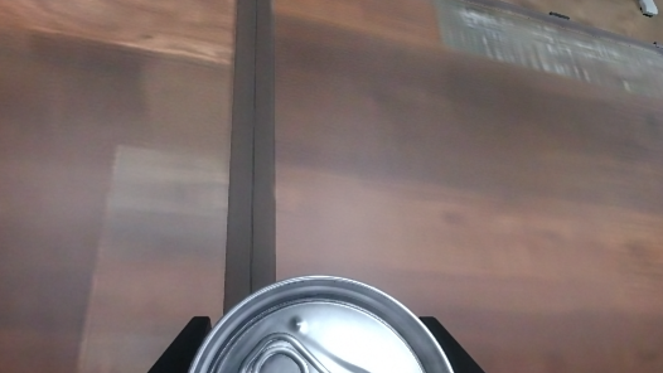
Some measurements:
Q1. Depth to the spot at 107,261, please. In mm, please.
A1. Around 183 mm.

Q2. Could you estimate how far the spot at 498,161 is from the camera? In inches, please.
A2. Around 11.5 in.

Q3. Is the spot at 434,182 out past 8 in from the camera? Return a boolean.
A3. True

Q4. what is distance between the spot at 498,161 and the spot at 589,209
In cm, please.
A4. Around 6.4 cm.

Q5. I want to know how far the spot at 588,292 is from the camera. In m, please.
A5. Around 0.271 m.

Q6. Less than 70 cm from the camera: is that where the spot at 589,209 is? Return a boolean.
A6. True

